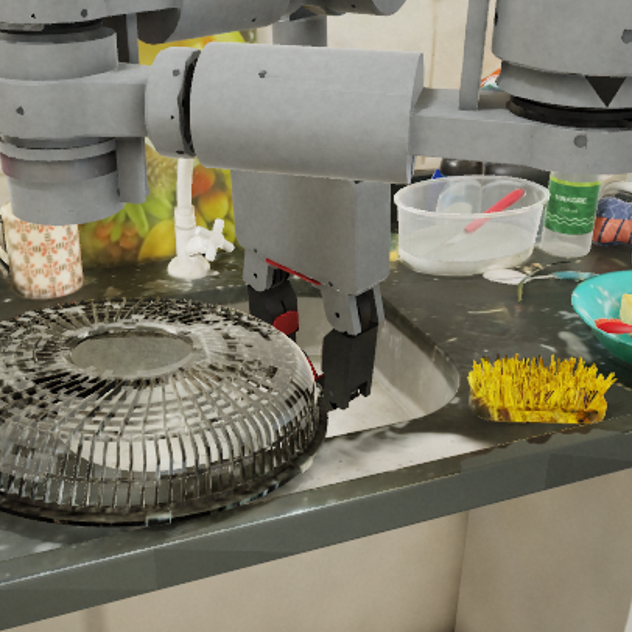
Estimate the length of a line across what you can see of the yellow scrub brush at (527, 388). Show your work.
Real size ≈ 12.2 cm
Edges: (470, 386), (605, 391)
Size in the image = √((605 - 470)² + (391 - 386)²) = 135 px
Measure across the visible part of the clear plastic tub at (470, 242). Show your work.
Real size ≈ 18.0 cm
Edges: (398, 224), (538, 224)
Size in the image = 538 - 398 = 140 px
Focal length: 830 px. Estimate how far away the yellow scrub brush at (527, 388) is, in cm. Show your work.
Distance = focal length × real size / size in the image = 830 × 12.2 / 135 = 75.0 cm
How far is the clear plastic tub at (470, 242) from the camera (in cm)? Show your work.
Distance = focal length × real size / size in the image = 830 × 18.0 / 140 = 106.7 cm
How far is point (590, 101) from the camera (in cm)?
40.1
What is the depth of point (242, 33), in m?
1.04
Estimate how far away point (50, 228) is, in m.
0.95
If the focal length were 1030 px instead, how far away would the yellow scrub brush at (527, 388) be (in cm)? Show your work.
Distance = focal length × real size / size in the image = 1030 × 12.2 / 135 = 93.1 cm
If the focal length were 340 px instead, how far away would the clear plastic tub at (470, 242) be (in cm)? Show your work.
Distance = focal length × real size / size in the image = 340 × 18.0 / 140 = 43.7 cm
